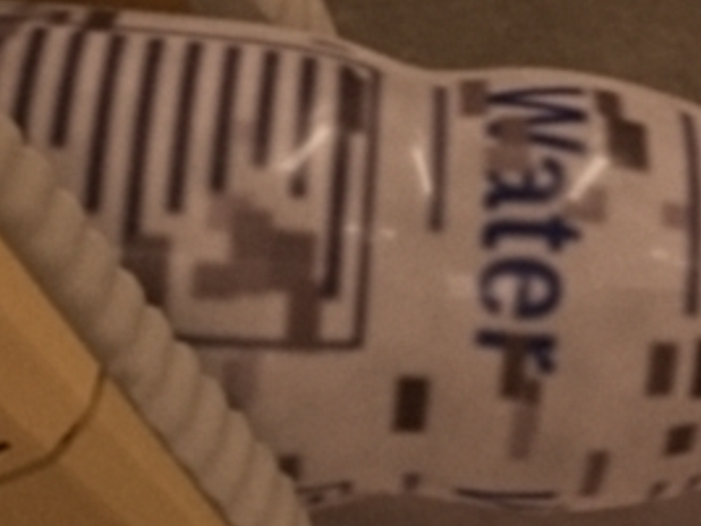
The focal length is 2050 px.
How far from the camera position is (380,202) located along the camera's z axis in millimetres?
243

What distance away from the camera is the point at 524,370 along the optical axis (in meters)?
0.244

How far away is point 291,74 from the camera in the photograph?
0.250 m

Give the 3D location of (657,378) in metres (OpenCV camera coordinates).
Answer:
(0.037, 0.014, 0.245)

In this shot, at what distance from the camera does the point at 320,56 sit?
0.255m

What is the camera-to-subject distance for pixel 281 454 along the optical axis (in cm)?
24.8

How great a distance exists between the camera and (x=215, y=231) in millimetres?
239

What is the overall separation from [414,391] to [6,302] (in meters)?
0.060

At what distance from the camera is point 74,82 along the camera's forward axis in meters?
0.246

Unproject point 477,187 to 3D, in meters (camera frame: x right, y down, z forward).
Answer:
(0.015, -0.009, 0.246)

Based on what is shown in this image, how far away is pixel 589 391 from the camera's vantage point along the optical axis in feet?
0.803

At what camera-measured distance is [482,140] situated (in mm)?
249

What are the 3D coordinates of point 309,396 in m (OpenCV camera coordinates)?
(-0.005, 0.016, 0.244)
